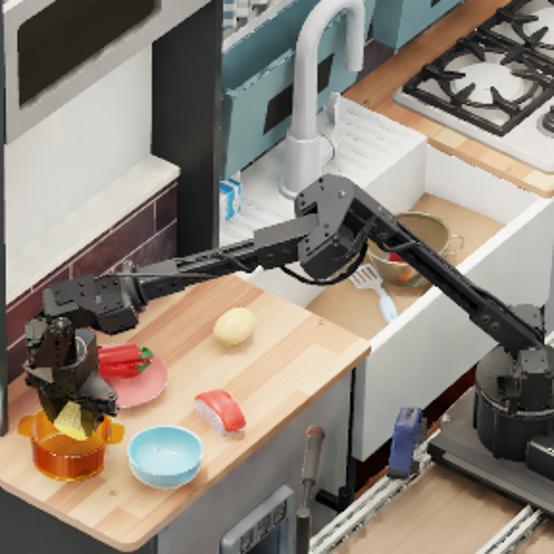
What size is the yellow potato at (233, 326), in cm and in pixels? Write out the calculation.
True span ≈ 3.8 cm
Opposite edges: (215, 326), (253, 326)
Apparent span = 253 − 215 = 38 px
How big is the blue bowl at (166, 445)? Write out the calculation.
True span ≈ 7.4 cm
Opposite edges: (126, 456), (203, 456)
Apparent span = 203 − 126 = 77 px
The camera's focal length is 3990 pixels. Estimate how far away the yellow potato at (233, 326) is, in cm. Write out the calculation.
Distance from the camera = focal length × true span ÷ apparent span = 3990 × 3.8 ÷ 38 = 399.0 cm
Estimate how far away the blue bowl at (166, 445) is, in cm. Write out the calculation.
Distance from the camera = focal length × true span ÷ apparent span = 3990 × 7.4 ÷ 77 = 383.5 cm
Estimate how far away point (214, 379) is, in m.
3.97
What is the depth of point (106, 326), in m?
3.69
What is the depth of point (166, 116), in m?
4.02
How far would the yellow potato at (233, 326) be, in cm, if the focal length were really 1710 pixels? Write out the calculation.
Distance from the camera = focal length × true span ÷ apparent span = 1710 × 3.8 ÷ 38 = 171.0 cm
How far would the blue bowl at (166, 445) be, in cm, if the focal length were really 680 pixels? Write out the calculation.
Distance from the camera = focal length × true span ÷ apparent span = 680 × 7.4 ÷ 77 = 65.4 cm
